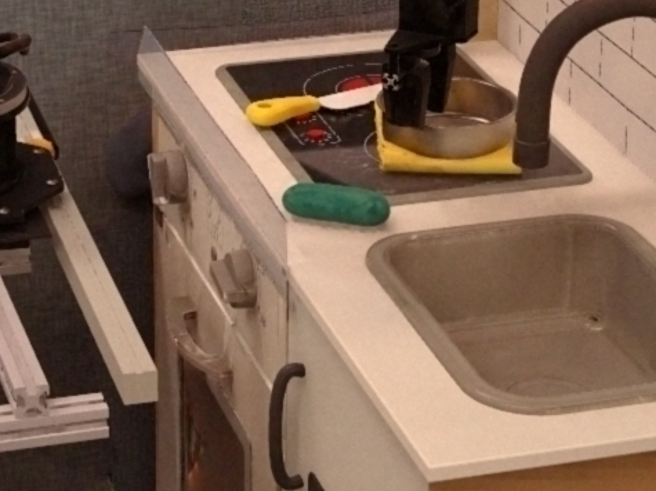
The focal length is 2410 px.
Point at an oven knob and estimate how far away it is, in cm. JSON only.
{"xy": [174, 182], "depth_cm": 177.9}
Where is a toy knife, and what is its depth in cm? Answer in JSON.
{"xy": [286, 106], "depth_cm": 171.5}
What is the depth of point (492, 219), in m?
1.574
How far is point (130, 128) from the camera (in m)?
1.954
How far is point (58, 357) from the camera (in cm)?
204.0
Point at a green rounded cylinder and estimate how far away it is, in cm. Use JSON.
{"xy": [348, 200], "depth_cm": 155.1}
